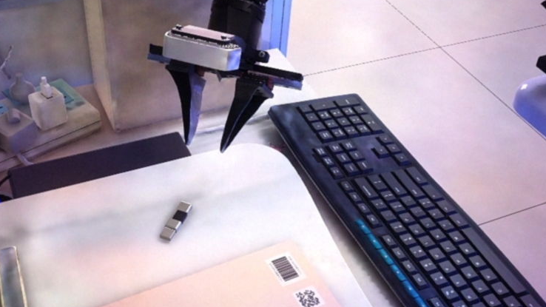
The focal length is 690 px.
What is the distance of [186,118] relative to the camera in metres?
0.718

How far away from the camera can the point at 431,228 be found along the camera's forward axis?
0.783m

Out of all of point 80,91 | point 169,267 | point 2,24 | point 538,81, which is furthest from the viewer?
point 538,81

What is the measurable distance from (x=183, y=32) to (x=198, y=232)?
0.660 feet

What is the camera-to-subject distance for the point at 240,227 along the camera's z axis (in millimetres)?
704

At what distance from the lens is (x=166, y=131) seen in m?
0.905

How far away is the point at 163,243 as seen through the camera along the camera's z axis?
67.9cm

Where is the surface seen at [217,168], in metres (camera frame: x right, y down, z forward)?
(-0.062, 0.017, 0.769)

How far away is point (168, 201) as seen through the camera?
72.4 centimetres

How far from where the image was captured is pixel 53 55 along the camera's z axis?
3.031 ft

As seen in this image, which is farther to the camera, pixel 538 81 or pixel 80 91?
pixel 538 81

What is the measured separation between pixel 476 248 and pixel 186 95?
36.4cm

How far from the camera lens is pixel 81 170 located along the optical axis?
761mm

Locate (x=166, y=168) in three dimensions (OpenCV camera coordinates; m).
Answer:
(-0.119, 0.016, 0.763)

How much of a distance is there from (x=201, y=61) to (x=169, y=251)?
0.617 feet

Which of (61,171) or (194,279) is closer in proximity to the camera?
(194,279)

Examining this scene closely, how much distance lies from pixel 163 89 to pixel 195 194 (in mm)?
202
